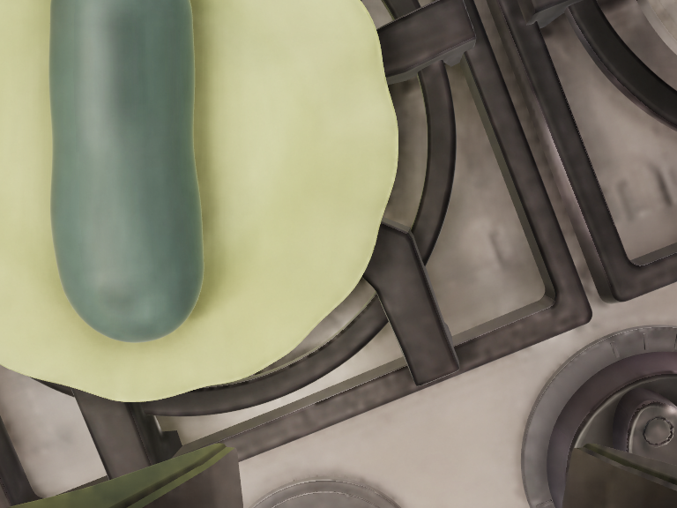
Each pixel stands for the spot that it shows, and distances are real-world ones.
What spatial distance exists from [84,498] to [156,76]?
0.357 ft

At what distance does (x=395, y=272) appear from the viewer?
7.58 inches

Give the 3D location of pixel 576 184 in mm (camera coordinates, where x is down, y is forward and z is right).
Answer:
(-14, 200, 49)

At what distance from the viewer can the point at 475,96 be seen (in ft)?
0.670

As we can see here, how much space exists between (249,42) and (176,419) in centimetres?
8.6

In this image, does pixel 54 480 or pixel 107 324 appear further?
pixel 54 480

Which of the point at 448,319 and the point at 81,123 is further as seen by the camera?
the point at 448,319

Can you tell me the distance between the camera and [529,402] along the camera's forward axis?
216 millimetres

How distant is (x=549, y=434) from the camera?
0.699 ft

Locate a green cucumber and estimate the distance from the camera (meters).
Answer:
[130,287], 0.166 meters

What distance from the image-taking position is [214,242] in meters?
0.188

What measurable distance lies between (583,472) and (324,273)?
0.286ft

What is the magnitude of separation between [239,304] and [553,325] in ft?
0.216

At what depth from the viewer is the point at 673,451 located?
7.60 inches

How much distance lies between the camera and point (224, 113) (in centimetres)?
18.6

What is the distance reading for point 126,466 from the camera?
0.648ft

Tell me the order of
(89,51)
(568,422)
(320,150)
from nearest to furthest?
(89,51)
(320,150)
(568,422)

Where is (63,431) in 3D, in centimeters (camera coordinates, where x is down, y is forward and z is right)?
(4.0, 21.8, -6.1)
